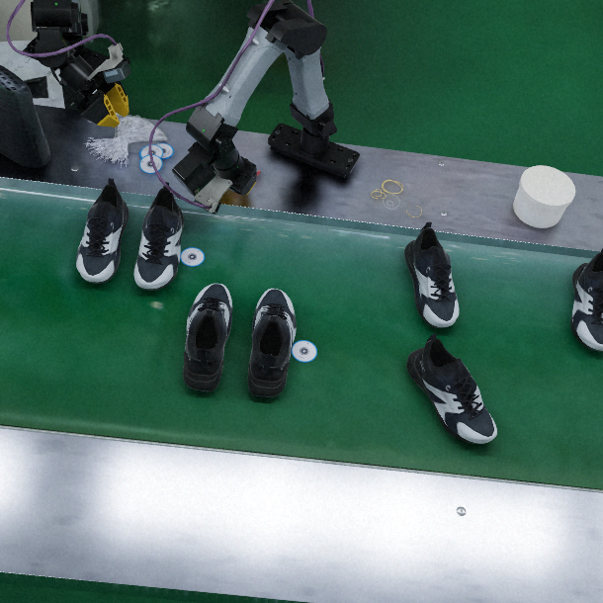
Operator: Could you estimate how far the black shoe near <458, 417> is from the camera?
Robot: 1.56 m
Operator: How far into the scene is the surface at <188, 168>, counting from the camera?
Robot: 1.65 m
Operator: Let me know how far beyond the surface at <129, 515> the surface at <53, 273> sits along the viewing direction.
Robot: 0.30 m
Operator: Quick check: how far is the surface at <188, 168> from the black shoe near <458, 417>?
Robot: 0.67 m
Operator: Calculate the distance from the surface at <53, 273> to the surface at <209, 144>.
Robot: 0.41 m
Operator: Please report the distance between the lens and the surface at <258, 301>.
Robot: 1.68 m
